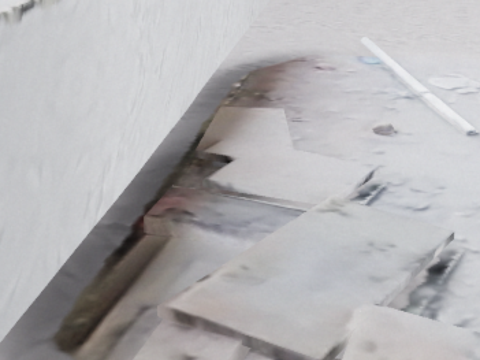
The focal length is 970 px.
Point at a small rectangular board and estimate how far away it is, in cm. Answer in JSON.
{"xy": [391, 338], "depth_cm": 90.1}
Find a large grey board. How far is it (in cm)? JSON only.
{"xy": [298, 278], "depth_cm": 100.7}
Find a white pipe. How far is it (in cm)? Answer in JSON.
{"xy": [424, 91], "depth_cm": 196.2}
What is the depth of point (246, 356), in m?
0.861
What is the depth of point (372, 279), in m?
1.028
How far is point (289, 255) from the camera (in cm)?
106.4
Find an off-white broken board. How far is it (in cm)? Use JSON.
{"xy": [305, 178], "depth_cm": 135.8}
